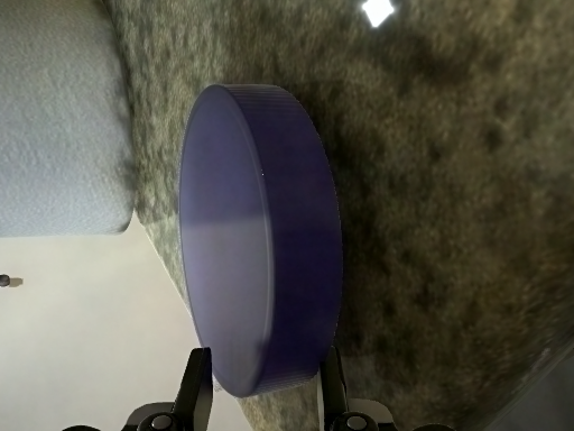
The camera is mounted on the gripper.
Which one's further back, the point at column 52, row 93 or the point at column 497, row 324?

the point at column 52, row 93

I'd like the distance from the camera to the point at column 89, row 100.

321 mm

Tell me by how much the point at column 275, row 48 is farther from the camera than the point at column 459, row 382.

45 mm

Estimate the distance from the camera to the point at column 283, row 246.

145 mm

